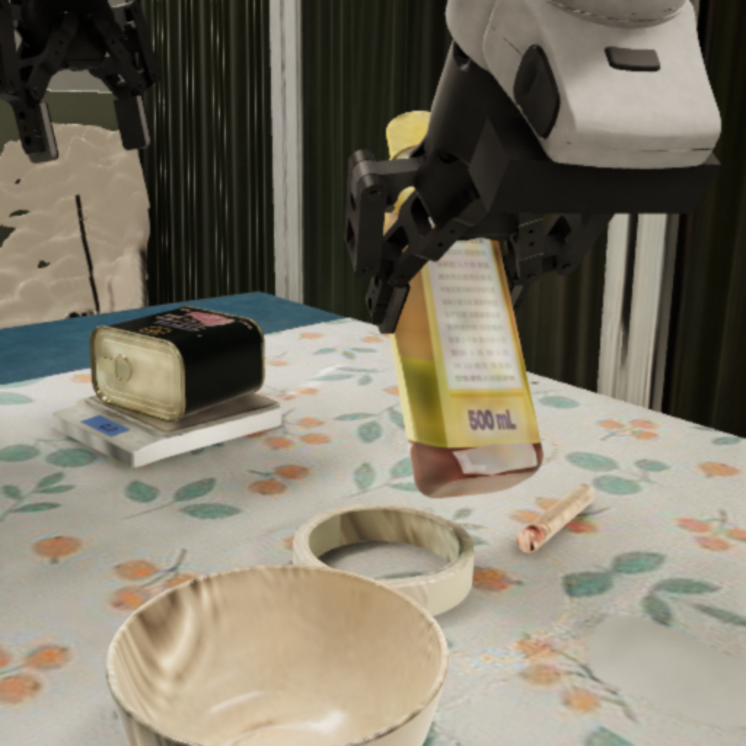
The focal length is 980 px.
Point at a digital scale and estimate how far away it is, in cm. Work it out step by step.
Location: (133, 437)
Edges: (61, 431), (261, 429)
Apparent size = √((261 − 61)² + (431 − 429)²) = 200 px
Physical size ≈ 13.9 cm
Distance from the camera = focal length × physical size ÷ apparent size = 980 × 13.9 ÷ 200 = 68.1 cm
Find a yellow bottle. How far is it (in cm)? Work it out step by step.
Location: (466, 334)
Edges: (397, 379), (522, 358)
Apparent size = √((522 − 397)² + (379 − 358)²) = 127 px
Physical size ≈ 6.6 cm
Distance from the camera = focal length × physical size ÷ apparent size = 980 × 6.6 ÷ 127 = 50.9 cm
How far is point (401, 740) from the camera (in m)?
0.31
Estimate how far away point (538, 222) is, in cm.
46.6
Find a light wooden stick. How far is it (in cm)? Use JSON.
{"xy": [558, 517], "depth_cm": 55.7}
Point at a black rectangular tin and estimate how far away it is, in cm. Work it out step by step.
Location: (158, 370)
Edges: (92, 384), (264, 343)
Apparent size = √((264 − 92)² + (384 − 343)²) = 177 px
Physical size ≈ 12.7 cm
Distance from the camera = focal length × physical size ÷ apparent size = 980 × 12.7 ÷ 177 = 70.3 cm
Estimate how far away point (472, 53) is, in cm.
38.1
